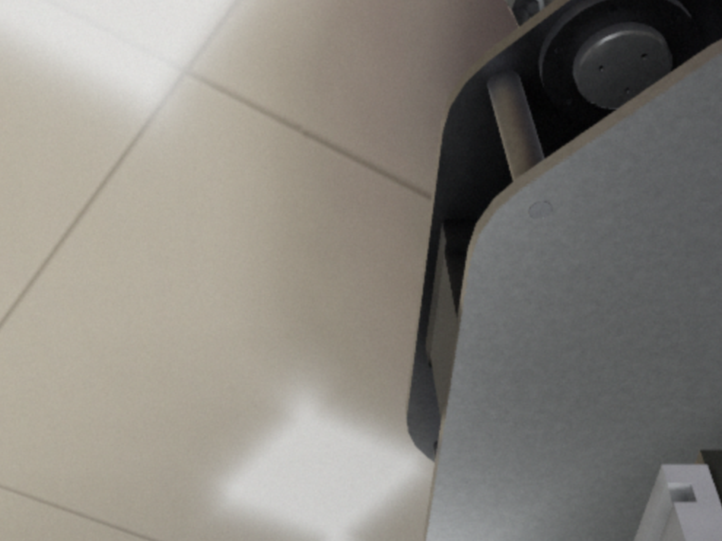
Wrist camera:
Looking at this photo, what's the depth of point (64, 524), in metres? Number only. 1.490
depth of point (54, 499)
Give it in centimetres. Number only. 145.6
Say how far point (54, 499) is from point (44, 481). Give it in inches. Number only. 1.4
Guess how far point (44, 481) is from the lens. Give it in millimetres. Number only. 1432
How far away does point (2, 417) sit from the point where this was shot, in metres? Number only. 1.351
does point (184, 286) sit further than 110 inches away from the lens No.
